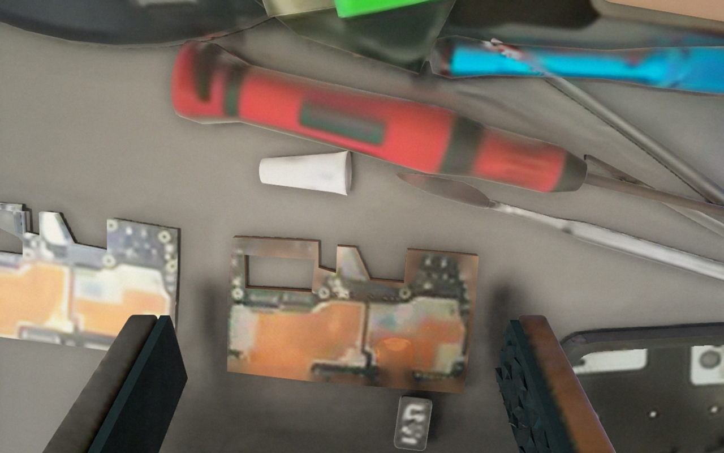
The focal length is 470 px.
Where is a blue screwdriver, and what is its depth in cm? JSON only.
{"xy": [698, 77], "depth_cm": 10.8}
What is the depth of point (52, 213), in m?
0.12
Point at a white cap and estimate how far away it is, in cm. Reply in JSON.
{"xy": [327, 175], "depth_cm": 11.4}
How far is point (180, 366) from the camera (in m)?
0.11
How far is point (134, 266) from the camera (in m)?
0.13
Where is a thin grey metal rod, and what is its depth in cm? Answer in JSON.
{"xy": [632, 129], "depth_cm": 11.7}
